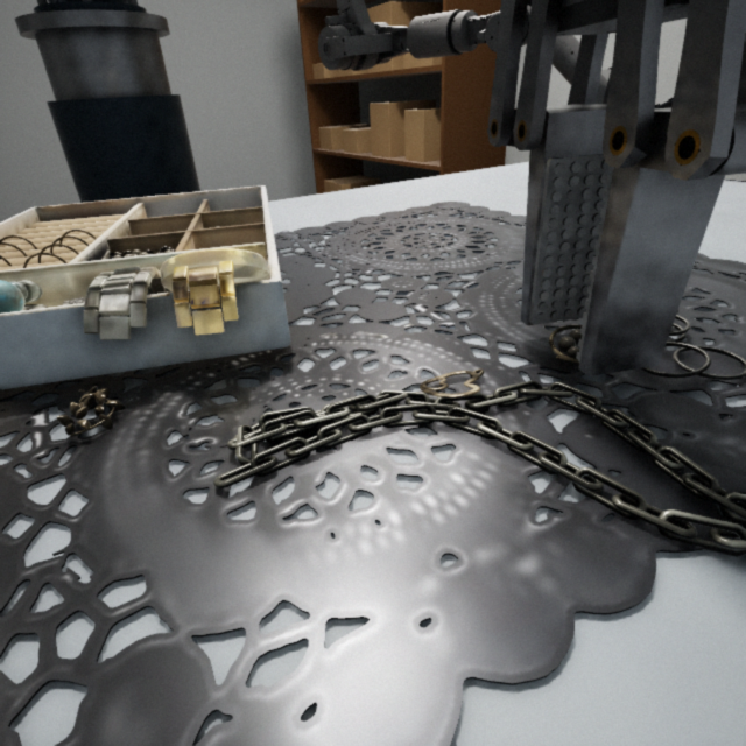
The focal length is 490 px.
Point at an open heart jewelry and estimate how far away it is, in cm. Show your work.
Pixel: (476, 389)
Endpoints: (419, 388), (473, 382)
Size in the image = √((473 - 419)² + (388 - 382)²) = 54 px
Physical size ≈ 1.6 cm
Distance from the camera = focal length · physical size / size in the image = 490 · 1.6 / 54 = 14.5 cm
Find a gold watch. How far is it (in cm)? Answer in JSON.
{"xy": [187, 273], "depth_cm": 14.8}
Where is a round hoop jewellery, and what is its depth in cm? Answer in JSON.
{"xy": [705, 367], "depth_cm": 14.6}
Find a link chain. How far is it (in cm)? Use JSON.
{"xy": [338, 419], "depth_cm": 13.5}
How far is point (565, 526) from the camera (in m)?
0.10
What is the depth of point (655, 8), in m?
0.10
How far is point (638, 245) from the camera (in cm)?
11.9
